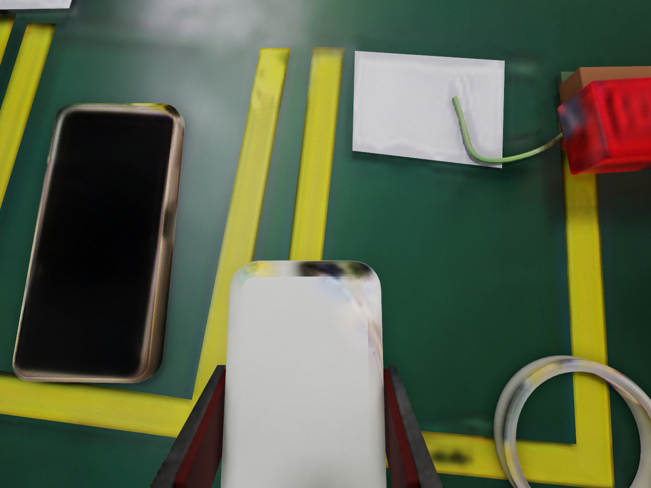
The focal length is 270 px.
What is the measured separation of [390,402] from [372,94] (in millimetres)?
188

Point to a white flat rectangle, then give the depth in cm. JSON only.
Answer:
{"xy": [411, 86], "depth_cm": 19.3}

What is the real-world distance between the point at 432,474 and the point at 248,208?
0.161 meters

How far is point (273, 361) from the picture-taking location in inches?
4.13

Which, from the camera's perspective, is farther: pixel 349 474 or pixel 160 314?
pixel 160 314

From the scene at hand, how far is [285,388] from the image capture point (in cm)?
10.4

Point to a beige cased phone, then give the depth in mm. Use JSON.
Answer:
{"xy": [118, 277], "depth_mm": 166}

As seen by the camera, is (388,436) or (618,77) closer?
(388,436)

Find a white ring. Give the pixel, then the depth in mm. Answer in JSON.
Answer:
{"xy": [507, 449], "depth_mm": 150}

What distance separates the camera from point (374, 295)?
109mm

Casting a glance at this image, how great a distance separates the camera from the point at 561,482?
0.157 metres

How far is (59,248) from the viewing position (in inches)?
6.67

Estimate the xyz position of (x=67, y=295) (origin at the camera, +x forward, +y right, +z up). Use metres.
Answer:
(0.165, -0.155, -0.031)

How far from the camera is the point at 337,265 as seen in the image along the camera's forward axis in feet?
0.367

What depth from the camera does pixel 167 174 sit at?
17.6 cm

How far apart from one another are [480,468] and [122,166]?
0.938 ft

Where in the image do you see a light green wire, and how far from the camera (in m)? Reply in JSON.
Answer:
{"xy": [481, 158], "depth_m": 0.179}

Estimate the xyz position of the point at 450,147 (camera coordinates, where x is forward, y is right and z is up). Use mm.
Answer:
(185, 85, 65)

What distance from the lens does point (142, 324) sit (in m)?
0.162

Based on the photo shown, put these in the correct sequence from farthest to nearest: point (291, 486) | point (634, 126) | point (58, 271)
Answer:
point (58, 271) → point (634, 126) → point (291, 486)

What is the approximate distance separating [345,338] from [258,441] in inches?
1.94
